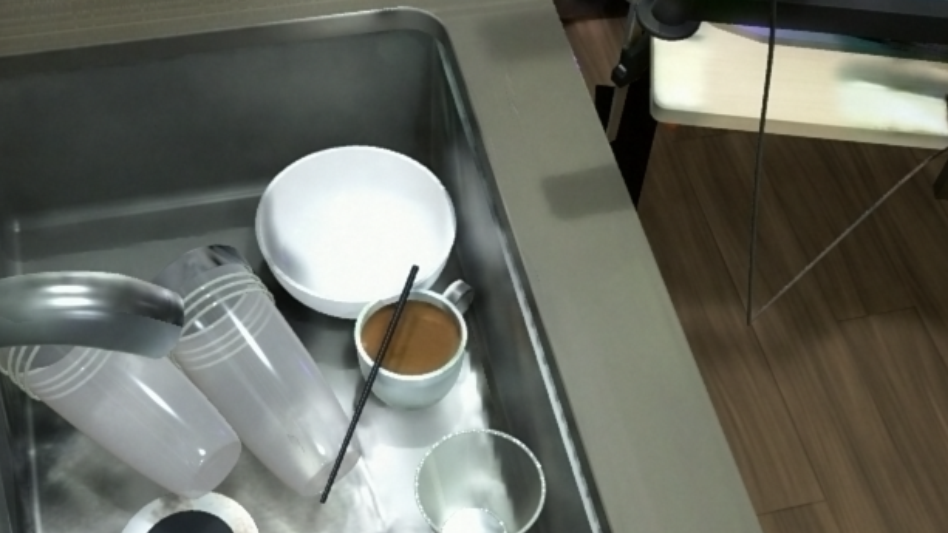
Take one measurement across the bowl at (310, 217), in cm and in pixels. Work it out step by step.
Real span ≈ 16.5 cm
Opposite edges: (267, 262), (446, 191)
Span in the image = sqrt((446 - 267)^2 + (262 - 191)^2) = 193 px
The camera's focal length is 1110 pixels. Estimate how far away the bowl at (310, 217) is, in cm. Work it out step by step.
Distance from the camera = focal length * real span / span in the image = 1110 * 16.5 / 193 = 94.9 cm
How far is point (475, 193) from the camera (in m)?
0.868
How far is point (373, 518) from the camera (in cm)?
88.0
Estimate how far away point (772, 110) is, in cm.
112.6
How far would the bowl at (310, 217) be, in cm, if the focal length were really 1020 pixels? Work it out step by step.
Distance from the camera = focal length * real span / span in the image = 1020 * 16.5 / 193 = 87.2 cm
